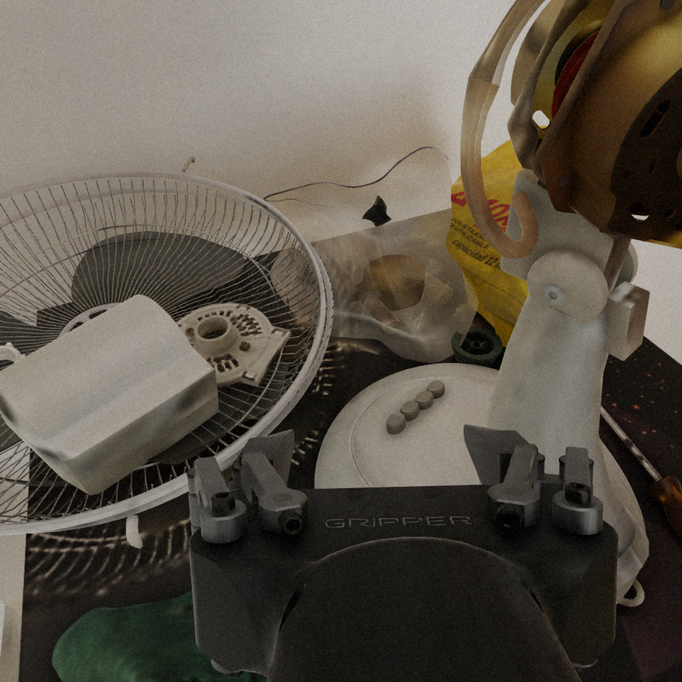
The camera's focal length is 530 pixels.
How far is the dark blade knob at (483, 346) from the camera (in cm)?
48.9
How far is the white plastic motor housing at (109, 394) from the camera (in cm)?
38.3
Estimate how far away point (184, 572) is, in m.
0.379
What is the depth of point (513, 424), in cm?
31.5
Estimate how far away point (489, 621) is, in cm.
6.9
